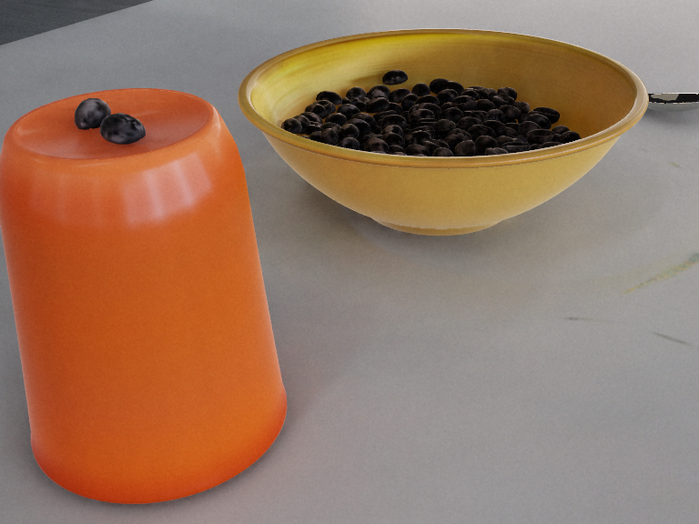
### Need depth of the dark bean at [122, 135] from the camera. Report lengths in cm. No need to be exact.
Around 19 centimetres.

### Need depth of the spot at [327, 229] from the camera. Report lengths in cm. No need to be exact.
Around 34 centimetres.

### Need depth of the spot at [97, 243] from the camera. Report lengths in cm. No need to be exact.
Around 19 centimetres.

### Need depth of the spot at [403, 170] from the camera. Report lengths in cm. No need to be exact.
Around 28 centimetres.

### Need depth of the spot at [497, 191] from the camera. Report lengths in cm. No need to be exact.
Around 29 centimetres.

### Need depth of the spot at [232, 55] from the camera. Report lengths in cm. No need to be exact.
Around 55 centimetres.

